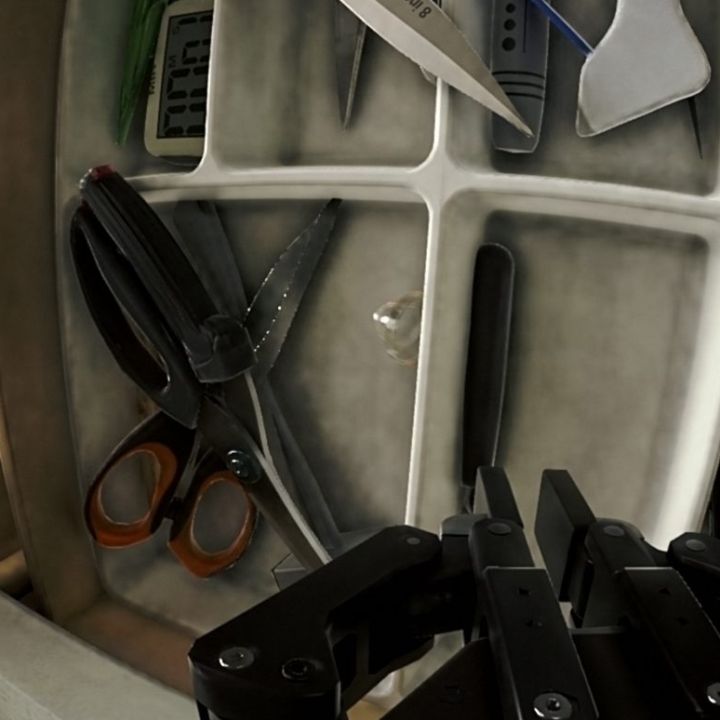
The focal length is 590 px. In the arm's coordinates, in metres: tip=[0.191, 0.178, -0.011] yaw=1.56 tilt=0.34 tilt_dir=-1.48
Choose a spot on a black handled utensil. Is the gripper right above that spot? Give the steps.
Black handled utensil: at (480, 420)
Going straight down, the gripper lands at: (551, 424)
Offset right in the picture ≈ -0.026 m
Offset up in the picture ≈ 0.002 m
Picture right, in the arm's axes = (cos(yaw), sin(yaw)) = (cos(1.56), sin(1.56)) = (0.011, 1.000)
Picture up, in the arm's axes = (-sin(yaw), cos(yaw)) = (-1.000, 0.011)
Move = offset right × picture right + offset up × picture up = -0.026 × (0.011, 1.000) + 0.002 × (-1.000, 0.011) = (-0.002, -0.026) m
New position = tip + move = (0.191, 0.178) + (-0.002, -0.026) = (0.189, 0.152) m
Distance to move = √((-0.002)² + (-0.026)²) = 0.026 m
Lined up (within 0.02 m)? 0.026 ≥ 0.02, so no
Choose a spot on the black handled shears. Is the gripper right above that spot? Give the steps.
Black handled shears: at (151, 271)
Going straight down, the gripper lands at: (551, 424)
Offset right in the picture ≈ -0.146 m
Offset up in the picture ≈ 0.056 m
Picture right, in the arm's axes = (cos(yaw), sin(yaw)) = (cos(1.56), sin(1.56)) = (0.011, 1.000)
Picture up, in the arm's axes = (-sin(yaw), cos(yaw)) = (-1.000, 0.011)
Move = offset right × picture right + offset up × picture up = -0.146 × (0.011, 1.000) + 0.056 × (-1.000, 0.011) = (-0.058, -0.145) m
New position = tip + move = (0.191, 0.178) + (-0.058, -0.145) = (0.133, 0.033) m
Distance to move = √((-0.058)² + (-0.145)²) = 0.156 m
Lined up (within 0.02 m)? 0.156 ≥ 0.02, so no
